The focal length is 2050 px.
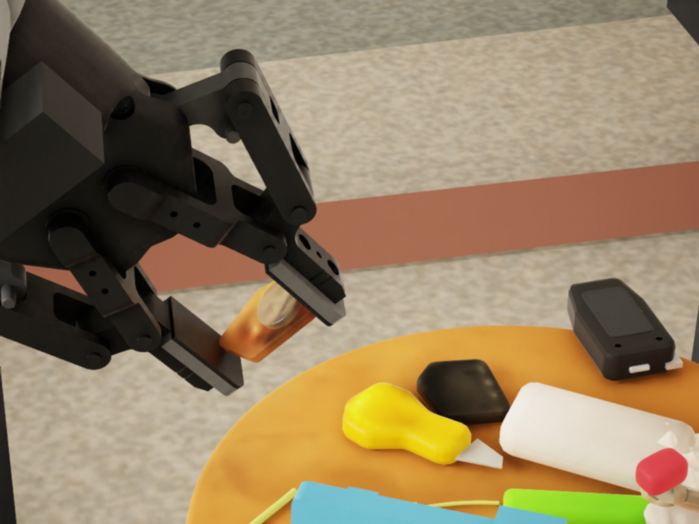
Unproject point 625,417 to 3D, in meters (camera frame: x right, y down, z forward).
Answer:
(0.128, 0.072, 0.951)

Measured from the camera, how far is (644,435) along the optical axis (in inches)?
37.03

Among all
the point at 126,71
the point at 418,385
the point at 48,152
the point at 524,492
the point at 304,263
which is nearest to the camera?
the point at 48,152

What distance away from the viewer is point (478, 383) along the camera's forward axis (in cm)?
99.5

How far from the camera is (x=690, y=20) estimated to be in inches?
51.52

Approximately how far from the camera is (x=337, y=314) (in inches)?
28.30

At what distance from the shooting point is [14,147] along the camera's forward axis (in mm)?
574

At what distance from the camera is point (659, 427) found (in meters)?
0.946

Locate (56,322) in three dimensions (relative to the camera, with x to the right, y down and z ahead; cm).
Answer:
(-10.1, 2.1, 70.7)

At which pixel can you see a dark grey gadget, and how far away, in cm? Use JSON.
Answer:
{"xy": [622, 335], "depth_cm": 101.1}

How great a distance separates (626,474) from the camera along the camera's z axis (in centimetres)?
93.0

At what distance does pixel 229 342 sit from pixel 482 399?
27.0 centimetres

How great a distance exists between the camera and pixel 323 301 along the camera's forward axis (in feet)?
2.343

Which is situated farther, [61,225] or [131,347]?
[131,347]

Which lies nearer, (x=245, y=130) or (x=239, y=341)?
(x=245, y=130)

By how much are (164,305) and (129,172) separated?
78mm

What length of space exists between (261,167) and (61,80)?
100 mm

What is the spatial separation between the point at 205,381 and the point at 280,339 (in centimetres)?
3.4
